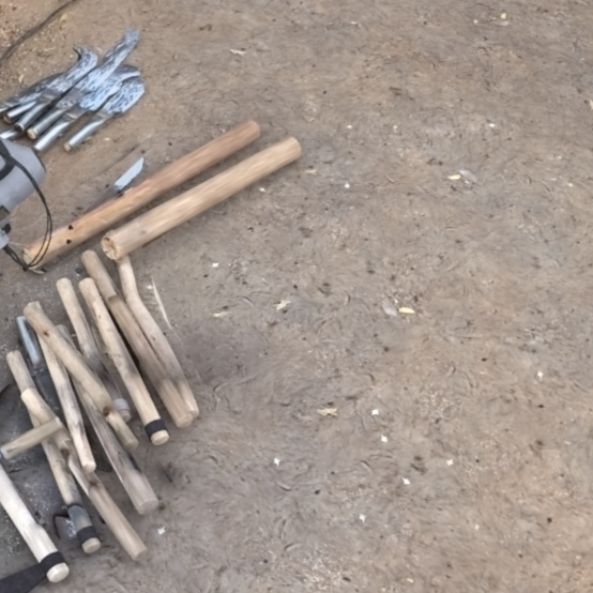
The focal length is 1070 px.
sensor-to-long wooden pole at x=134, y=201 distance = 300 centimeters.
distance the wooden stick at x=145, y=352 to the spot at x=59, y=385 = 23 centimeters.
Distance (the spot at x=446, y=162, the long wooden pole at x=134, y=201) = 100 centimeters.
